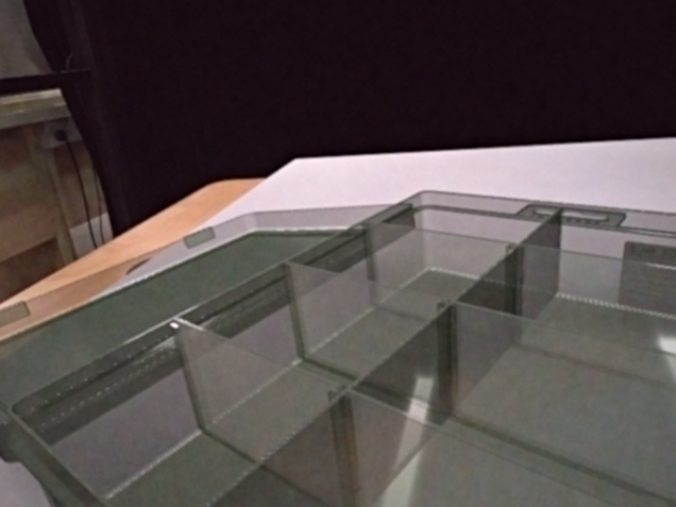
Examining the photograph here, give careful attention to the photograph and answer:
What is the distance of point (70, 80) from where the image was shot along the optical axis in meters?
1.22

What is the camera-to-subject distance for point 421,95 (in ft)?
4.21

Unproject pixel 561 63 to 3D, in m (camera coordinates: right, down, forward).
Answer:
(0.502, -0.427, 1.202)

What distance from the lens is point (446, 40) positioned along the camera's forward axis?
1.25 meters

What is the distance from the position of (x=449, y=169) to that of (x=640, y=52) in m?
0.94

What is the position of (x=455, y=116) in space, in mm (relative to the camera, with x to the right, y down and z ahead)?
(290, -339, 1315)

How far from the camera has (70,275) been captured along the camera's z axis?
377 mm

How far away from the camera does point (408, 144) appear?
1.33 metres

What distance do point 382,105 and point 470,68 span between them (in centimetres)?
22.7

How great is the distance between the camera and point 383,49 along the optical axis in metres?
1.29

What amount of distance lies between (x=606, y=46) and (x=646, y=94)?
15.4 cm

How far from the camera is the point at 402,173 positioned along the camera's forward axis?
1.534ft

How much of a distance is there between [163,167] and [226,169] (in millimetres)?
213

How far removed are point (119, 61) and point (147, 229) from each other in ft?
4.05

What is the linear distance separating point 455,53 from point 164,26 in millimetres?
783

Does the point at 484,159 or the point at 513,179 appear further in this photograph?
the point at 484,159

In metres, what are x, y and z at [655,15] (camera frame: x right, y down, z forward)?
(0.659, -0.494, 1.119)

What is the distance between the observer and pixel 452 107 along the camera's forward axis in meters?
1.31

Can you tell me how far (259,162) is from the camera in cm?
147.0
